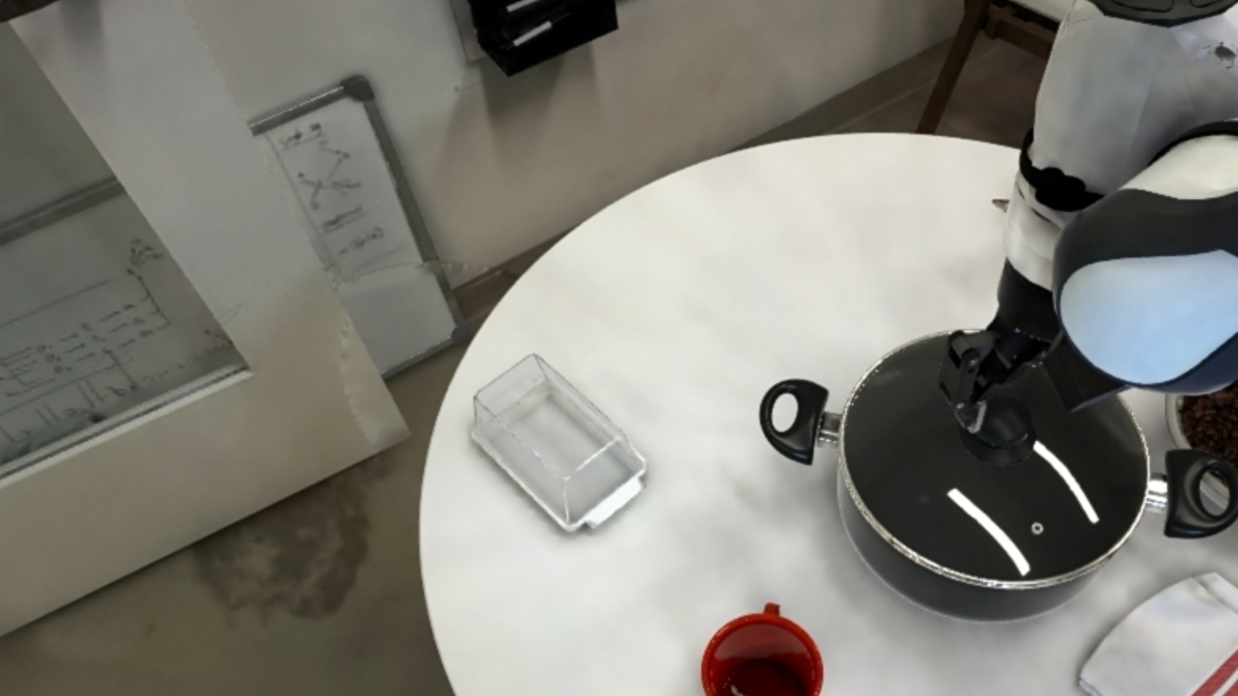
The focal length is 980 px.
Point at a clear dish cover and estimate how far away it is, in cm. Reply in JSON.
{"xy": [540, 454], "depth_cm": 86.2}
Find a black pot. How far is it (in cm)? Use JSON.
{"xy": [953, 597], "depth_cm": 77.2}
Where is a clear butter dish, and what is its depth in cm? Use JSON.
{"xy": [624, 494], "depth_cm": 90.2}
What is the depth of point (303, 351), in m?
1.584
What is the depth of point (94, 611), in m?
1.706
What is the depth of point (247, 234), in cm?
138.4
